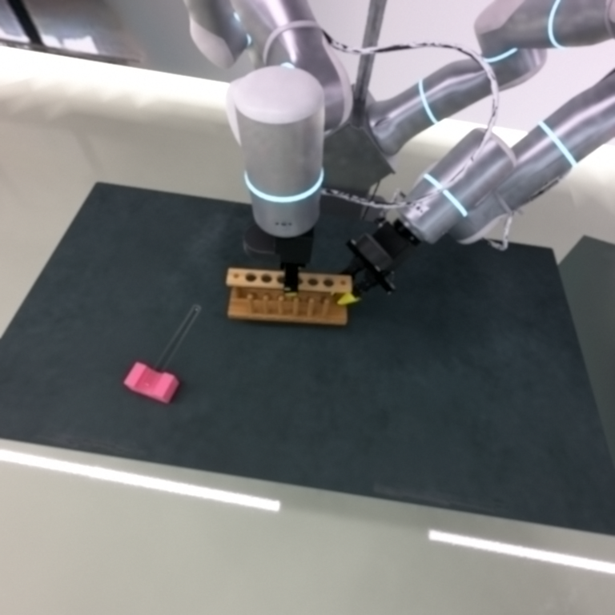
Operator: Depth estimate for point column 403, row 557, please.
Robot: 122.6 cm
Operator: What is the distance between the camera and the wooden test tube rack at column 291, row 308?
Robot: 75.5 cm
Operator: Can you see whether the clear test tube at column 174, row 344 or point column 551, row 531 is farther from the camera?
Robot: point column 551, row 531
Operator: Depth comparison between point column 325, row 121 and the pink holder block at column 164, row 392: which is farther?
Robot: the pink holder block at column 164, row 392
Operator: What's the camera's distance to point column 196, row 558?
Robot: 118.6 cm
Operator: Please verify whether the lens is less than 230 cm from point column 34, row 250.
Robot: yes
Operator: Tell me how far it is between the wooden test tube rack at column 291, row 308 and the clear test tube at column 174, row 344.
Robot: 24.2 cm
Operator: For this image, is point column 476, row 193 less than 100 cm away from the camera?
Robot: yes
